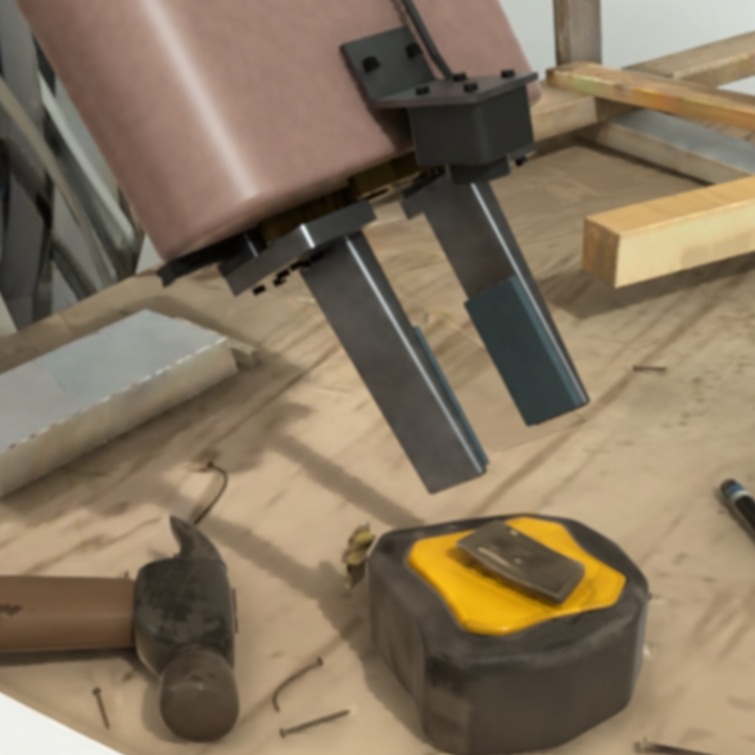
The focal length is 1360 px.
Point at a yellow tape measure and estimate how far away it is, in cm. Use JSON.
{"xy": [547, 638], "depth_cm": 38.3}
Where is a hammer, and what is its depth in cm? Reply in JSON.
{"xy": [177, 593], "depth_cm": 42.9}
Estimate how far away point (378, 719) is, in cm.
41.2
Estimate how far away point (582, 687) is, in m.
0.388
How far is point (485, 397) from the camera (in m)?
0.591
